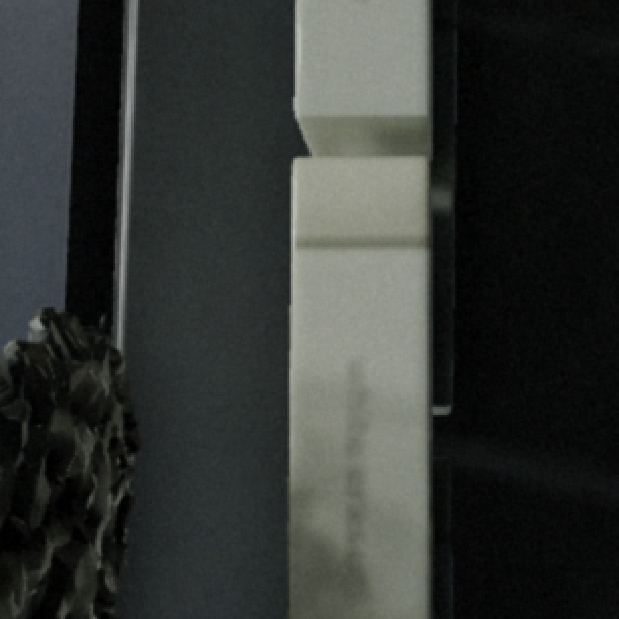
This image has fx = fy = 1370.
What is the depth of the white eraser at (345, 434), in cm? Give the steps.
Physical size: about 1.1 cm
Opposite edges: (289, 434), (432, 434)
Apparent size = 432 - 289 = 143 px
Depth = focal length * physical size / apparent size = 1370 * 1.1 / 143 = 10.5 cm
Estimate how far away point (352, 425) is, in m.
0.102
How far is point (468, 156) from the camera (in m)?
0.141
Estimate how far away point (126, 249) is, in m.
0.140
